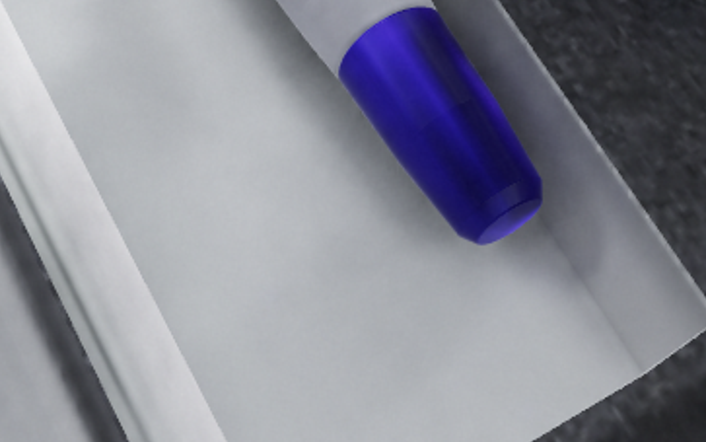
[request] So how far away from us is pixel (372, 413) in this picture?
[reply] About 143mm
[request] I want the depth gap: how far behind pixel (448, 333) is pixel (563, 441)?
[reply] About 759mm
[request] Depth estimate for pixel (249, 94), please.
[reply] About 159mm
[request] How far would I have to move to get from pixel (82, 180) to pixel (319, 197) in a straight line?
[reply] About 31mm
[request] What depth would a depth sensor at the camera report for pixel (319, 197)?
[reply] About 153mm
